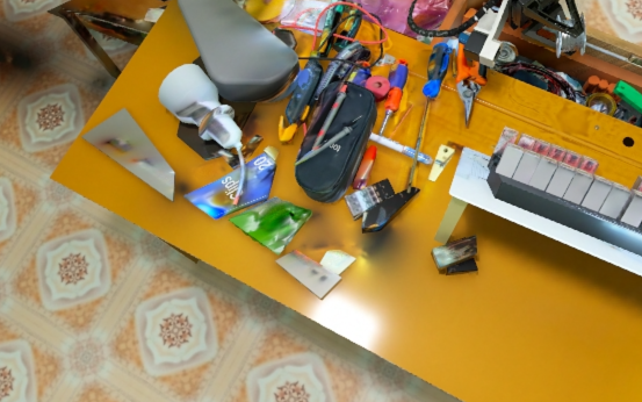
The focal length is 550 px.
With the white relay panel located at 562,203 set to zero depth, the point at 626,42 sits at 324 millimetres.
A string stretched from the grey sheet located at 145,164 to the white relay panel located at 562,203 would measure 663 millimetres.
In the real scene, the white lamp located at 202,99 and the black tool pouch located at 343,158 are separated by 251 millimetres, point to point.
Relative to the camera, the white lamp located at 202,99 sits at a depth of 893 millimetres.
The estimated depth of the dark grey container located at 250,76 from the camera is 904 millimetres.
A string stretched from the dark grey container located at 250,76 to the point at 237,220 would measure 238 millimetres.
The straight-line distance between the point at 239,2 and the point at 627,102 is 747 millimetres.
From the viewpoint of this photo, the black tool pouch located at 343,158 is 858 millimetres away.
